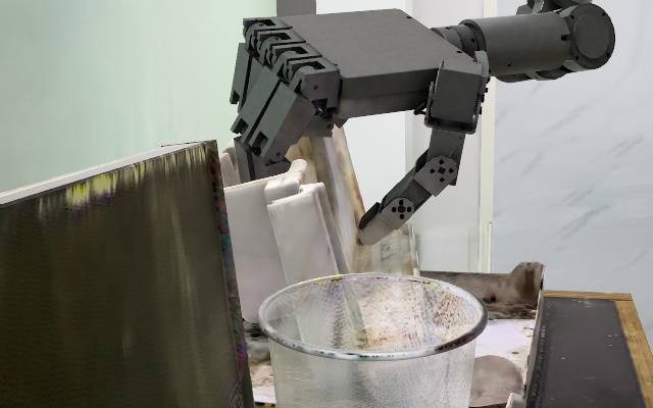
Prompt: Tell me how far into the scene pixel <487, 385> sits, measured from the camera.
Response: About 0.636 m from the camera.

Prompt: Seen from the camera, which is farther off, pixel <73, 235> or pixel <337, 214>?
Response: The more distant is pixel <337, 214>.

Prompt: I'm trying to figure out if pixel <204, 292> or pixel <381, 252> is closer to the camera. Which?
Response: The closer one is pixel <204, 292>.

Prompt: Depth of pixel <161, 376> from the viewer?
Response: Somewhere near 0.403 m.

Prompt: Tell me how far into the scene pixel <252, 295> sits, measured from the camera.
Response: Looks like 0.701 m.

